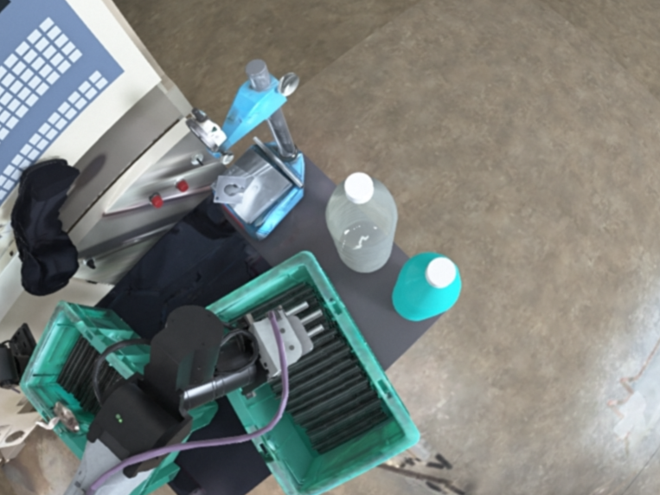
Of the two, the clear plastic bottle at 363,241 and the green bin at 54,357, which is closest to the camera? Tell me briefly.

The clear plastic bottle is the nearer one.

Which one is more in the foreground, the blue stand at 244,114 or the silver slotted plate at 238,181? Tell me briefly.

The blue stand sits closer.

What is the depth value of point 354,434 in cm? Tell me briefly.

Its depth is about 63 cm.

In terms of distance from the camera, does point 174,331 exceed point 101,379?

No.

Where along the depth axis is point 161,142, counting from the camera in cm? Tell me briefly.

60 cm from the camera.

Which one is deeper in the image, point 262,225 or point 24,215? Tell me briefly.

Point 262,225 is the farther one.

Depth to point 433,264, please. [cm] Tell me briefly.

About 41 cm.

